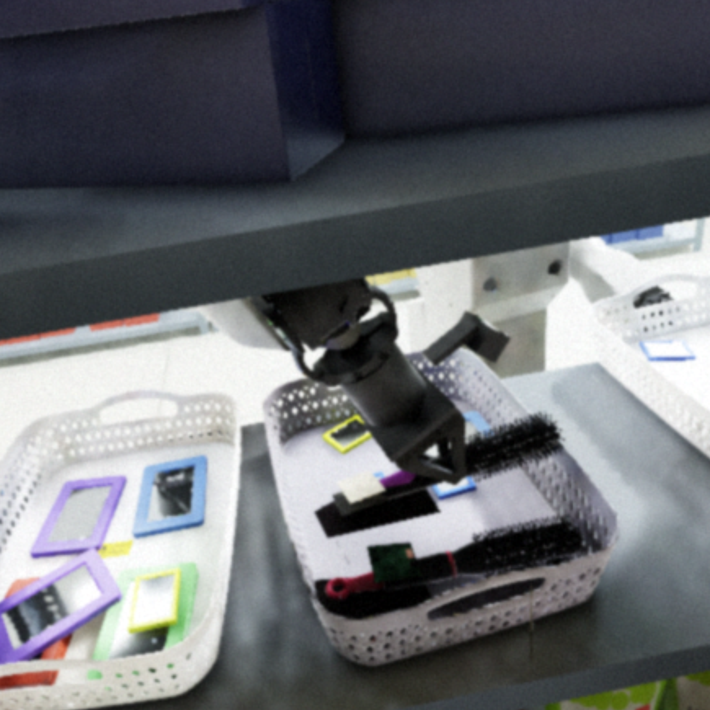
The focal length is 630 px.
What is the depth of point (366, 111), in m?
0.415
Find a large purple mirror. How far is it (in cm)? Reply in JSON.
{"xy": [75, 508], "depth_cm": 68.4}
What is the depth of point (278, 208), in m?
0.307
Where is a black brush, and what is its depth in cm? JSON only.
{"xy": [351, 505], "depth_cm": 52.9}
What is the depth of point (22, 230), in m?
0.333
